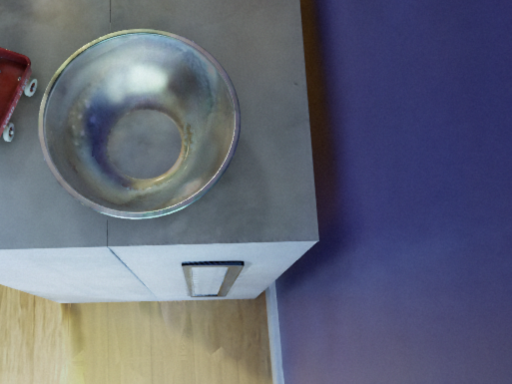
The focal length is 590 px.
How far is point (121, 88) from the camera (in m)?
0.65
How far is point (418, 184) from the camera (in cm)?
41.5
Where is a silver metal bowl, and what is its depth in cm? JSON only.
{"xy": [169, 106], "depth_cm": 65.5}
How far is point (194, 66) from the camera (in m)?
0.62
